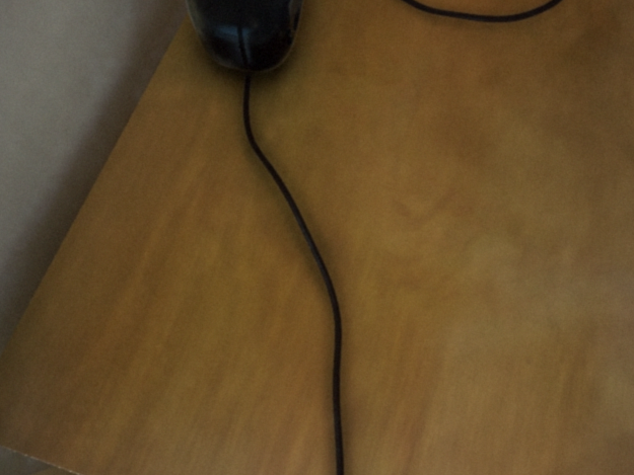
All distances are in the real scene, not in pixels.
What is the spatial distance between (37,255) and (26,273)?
0.01 metres

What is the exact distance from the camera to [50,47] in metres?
0.23

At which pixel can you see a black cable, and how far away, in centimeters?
(474,16), 29.7 centimeters

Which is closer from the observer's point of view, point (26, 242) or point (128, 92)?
point (26, 242)

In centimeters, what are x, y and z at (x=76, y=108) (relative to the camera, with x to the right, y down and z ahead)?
(-13.6, -7.3, 26.4)

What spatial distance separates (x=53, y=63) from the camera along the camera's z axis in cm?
23.3

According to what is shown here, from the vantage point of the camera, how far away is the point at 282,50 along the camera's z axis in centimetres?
27.5

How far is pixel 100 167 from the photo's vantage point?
31.2 centimetres

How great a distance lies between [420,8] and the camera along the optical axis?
12.31 inches

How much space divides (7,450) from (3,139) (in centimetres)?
22.0

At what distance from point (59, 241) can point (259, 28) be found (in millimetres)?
178

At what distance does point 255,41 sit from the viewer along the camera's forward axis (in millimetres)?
261

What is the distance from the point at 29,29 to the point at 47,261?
5.38 inches

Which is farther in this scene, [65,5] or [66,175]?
[66,175]

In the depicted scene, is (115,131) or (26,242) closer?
(26,242)

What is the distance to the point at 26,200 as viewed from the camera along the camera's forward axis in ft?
0.81

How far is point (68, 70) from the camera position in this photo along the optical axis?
0.25 meters

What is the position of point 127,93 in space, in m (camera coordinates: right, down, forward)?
(-0.128, -0.097, 0.314)
